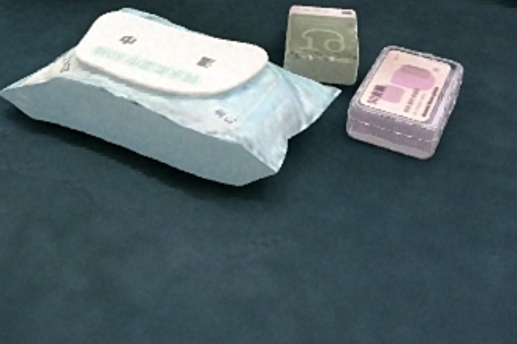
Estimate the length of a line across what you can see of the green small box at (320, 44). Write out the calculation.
Physical size: about 5.1 cm
Edges: (286, 41), (358, 48)
Apparent size = sqrt((358 - 286)^2 + (48 - 41)^2) = 72 px
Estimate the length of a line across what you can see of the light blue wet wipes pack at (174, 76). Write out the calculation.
Physical size: about 8.6 cm
Edges: (146, 156), (191, 30)
Apparent size = sqrt((191 - 146)^2 + (156 - 30)^2) = 134 px
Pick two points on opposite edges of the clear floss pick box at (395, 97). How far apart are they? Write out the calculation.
Physical size: about 5.8 cm
Edges: (360, 86), (450, 114)
Apparent size = sqrt((450 - 360)^2 + (114 - 86)^2) = 94 px
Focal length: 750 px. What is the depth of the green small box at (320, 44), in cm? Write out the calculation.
Depth = focal length * physical size / apparent size = 750 * 5.1 / 72 = 53.1 cm
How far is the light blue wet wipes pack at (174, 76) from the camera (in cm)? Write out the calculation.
Depth = focal length * physical size / apparent size = 750 * 8.6 / 134 = 48.1 cm
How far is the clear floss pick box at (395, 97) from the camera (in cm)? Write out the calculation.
Depth = focal length * physical size / apparent size = 750 * 5.8 / 94 = 46.3 cm
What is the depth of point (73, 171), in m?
0.452
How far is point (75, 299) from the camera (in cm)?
37.3
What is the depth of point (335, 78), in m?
0.530
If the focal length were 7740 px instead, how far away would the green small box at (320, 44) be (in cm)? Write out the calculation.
Depth = focal length * physical size / apparent size = 7740 * 5.1 / 72 = 548.2 cm
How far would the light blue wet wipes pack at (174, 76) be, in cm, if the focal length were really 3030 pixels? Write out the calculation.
Depth = focal length * physical size / apparent size = 3030 * 8.6 / 134 = 194.5 cm
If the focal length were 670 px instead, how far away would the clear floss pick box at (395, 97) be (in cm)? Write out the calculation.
Depth = focal length * physical size / apparent size = 670 * 5.8 / 94 = 41.3 cm
